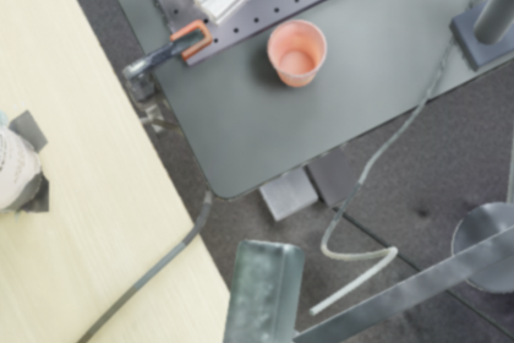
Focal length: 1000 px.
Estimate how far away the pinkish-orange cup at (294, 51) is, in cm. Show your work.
Real span ≈ 6.3 cm
Endpoints: (276, 70), (319, 28)
Span in pixels = √((319 − 276)² + (70 − 28)²) = 60 px
Depth = focal length × real span / span in pixels = 1000 × 6.3 / 60 = 105.0 cm
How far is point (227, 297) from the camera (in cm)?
107.8
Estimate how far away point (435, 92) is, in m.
1.114
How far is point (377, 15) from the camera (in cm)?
112.9
